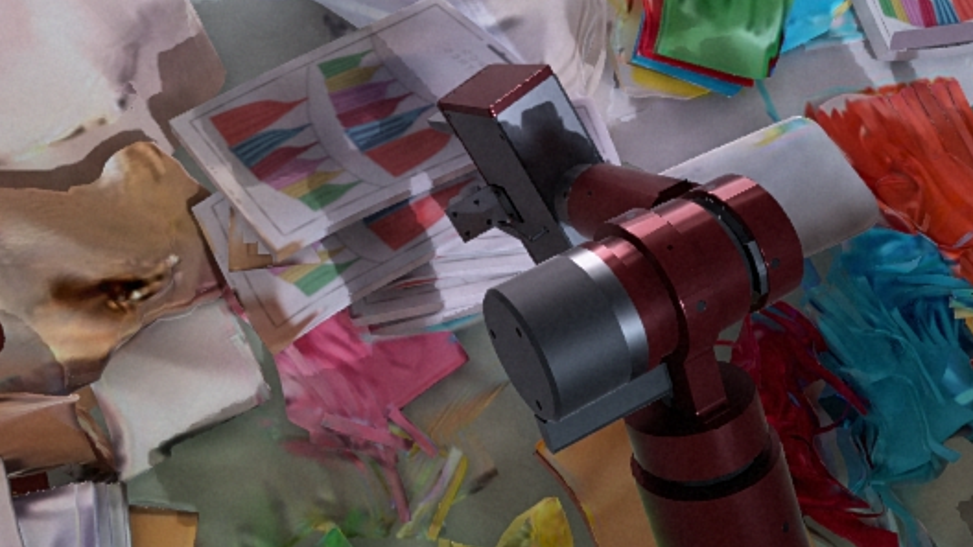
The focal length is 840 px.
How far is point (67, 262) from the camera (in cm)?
64.6
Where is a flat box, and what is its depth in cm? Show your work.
Pixel: (389, 80)
Edge pixels: (219, 191), (513, 53)
Apparent size = √((513 − 219)² + (191 − 53)²) = 325 px
True size ≈ 25.8 cm
Distance from the camera = focal length × true size / apparent size = 840 × 25.8 / 325 = 66.7 cm
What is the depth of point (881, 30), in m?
0.881
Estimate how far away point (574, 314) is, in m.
0.305
